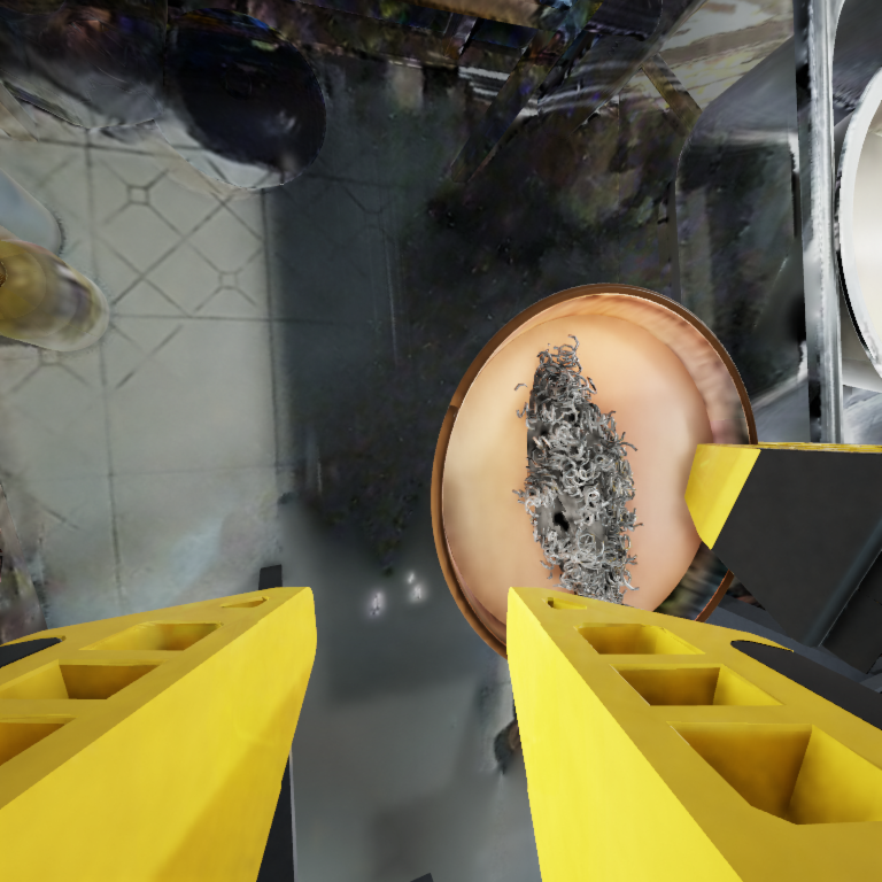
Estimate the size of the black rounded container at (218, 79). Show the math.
Real size ≈ 30.0 cm
Opposite edges: (230, 184), (254, 18)
Size in the image = √((254 − 230)² + (184 − 18)²) = 168 px
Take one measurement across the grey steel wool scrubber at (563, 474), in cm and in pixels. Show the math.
Real size ≈ 3.3 cm
Opposite edges: (526, 478), (631, 468)
Size in the image = √((631 − 526)² + (478 − 468)²) = 105 px
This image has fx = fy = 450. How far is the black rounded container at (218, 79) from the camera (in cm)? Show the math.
Distance from the camera = focal length × real size ÷ size in the image = 450 × 30.0 ÷ 168 = 80.4 cm
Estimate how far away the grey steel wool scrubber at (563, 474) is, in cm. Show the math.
Distance from the camera = focal length × real size ÷ size in the image = 450 × 3.3 ÷ 105 = 14.1 cm
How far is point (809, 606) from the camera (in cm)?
12.8
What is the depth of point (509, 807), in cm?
120.2
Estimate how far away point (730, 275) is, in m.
0.492
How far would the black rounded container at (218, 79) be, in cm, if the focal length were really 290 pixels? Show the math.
Distance from the camera = focal length × real size ÷ size in the image = 290 × 30.0 ÷ 168 = 51.8 cm
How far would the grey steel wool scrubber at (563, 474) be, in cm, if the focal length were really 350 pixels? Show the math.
Distance from the camera = focal length × real size ÷ size in the image = 350 × 3.3 ÷ 105 = 11.0 cm
